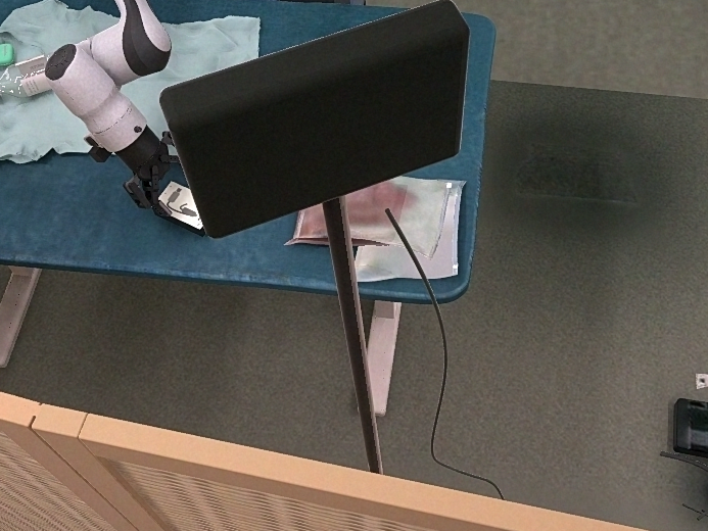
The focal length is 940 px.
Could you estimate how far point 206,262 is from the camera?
1735mm

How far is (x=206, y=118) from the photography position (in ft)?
2.042

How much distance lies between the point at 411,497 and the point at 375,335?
6.171 ft

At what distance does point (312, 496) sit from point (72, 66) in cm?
113.5

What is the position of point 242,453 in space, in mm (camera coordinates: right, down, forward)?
(-67, 114, 567)

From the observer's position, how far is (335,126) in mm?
677

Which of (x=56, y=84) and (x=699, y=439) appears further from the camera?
(x=699, y=439)

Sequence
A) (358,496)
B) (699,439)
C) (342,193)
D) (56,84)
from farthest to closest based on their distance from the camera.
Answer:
(699,439) → (56,84) → (342,193) → (358,496)

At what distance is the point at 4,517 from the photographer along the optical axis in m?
1.143

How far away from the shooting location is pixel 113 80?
63.51 inches

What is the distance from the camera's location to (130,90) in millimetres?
1944

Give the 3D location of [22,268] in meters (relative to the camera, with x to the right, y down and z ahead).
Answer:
(-0.889, 0.007, 2.524)

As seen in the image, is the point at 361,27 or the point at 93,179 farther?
the point at 93,179

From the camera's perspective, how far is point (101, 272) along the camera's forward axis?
69.15 inches

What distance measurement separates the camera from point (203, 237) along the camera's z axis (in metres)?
1.763

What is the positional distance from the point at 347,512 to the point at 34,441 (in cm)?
21.1

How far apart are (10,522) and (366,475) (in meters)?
0.783

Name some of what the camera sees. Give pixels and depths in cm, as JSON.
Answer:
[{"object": "black panel stand", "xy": [301, 159], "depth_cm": 69.6}]
